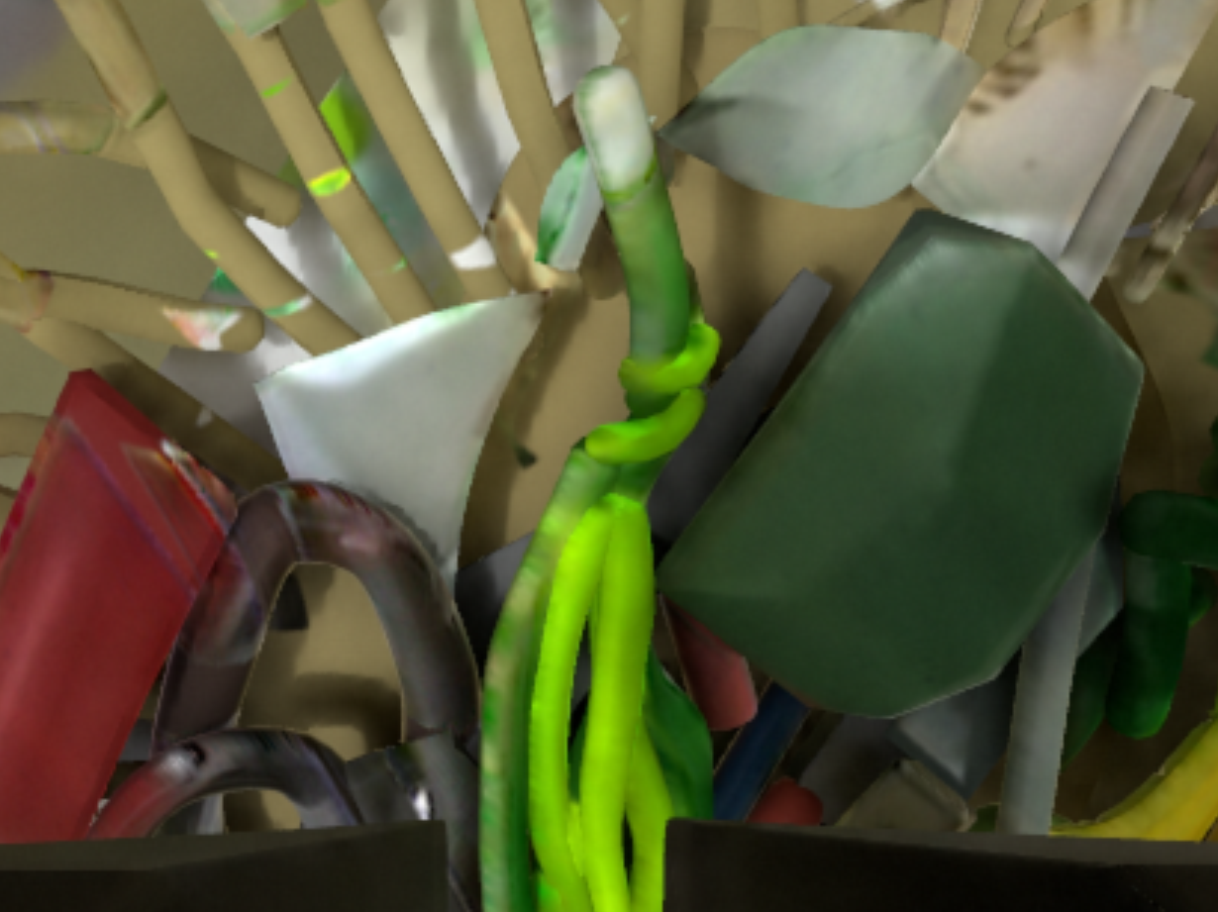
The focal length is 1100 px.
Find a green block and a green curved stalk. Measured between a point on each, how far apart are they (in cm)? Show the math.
Green block: pixel (937, 554), depth ≈ 14.1 cm
Green curved stalk: pixel (542, 785), depth ≈ 16.3 cm
Gap across the image ≈ 6.1 cm
Depth gap = 16.3 − 14.1 = 2.2 cm
Total distance = √(gap across the image² + depth gap²) = √(6.1² + 2.2²) = 6.5 cm
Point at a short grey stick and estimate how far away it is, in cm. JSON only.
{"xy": [1103, 209], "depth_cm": 16.1}
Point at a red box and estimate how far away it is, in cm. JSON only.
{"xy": [25, 649], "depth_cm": 15.3}
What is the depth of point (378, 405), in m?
0.160
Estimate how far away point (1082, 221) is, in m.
0.164
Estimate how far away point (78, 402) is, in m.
0.150
